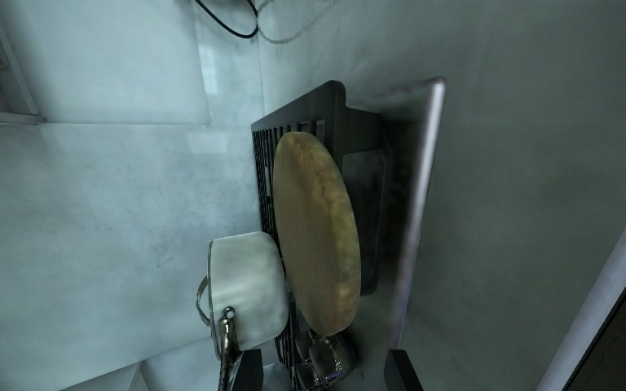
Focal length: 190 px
Q1. how should the end effector move to reach the stove grate at (366, 127), relative to itself
A1. right: 3.1 cm, up: 10.6 cm, forward: 7.0 cm

Q2. Distance from the jaw tips to the round brown disc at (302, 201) along the approach axis?
A2. 7.0 cm

Q3. Give the distance from the end effector fingertips to the white saucepan at (243, 322).
A3. 23.8 cm

Q4. is the round brown disc more right than the gripper fingers
Reply YES or NO.
A4. NO

